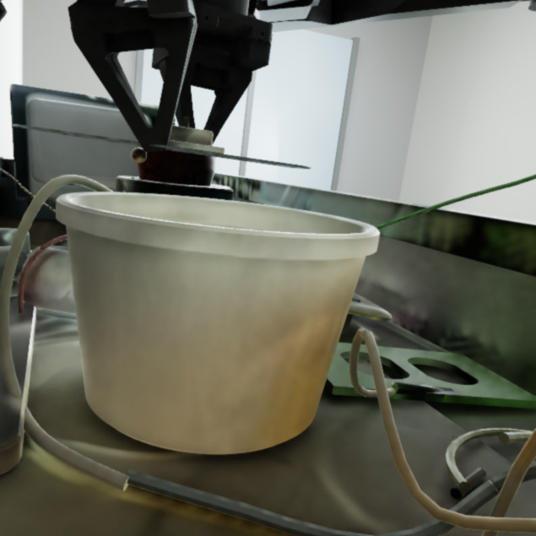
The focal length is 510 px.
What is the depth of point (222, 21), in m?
0.370
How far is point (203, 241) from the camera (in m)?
0.137
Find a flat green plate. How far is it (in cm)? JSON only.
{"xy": [490, 390], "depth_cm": 24.8}
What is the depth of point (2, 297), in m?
0.200
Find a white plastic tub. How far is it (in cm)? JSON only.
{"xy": [162, 273], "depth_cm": 14.5}
